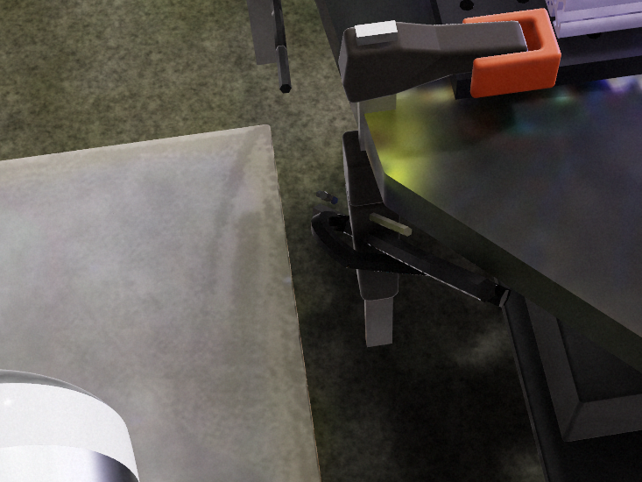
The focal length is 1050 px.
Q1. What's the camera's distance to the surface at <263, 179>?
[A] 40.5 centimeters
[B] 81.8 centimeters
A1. B

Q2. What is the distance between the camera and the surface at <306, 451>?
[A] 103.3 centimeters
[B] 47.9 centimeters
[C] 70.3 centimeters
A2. C

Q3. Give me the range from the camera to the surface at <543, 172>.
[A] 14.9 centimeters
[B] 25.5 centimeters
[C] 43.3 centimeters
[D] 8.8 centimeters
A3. C

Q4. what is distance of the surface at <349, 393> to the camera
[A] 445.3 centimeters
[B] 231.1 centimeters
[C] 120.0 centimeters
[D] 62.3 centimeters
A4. C

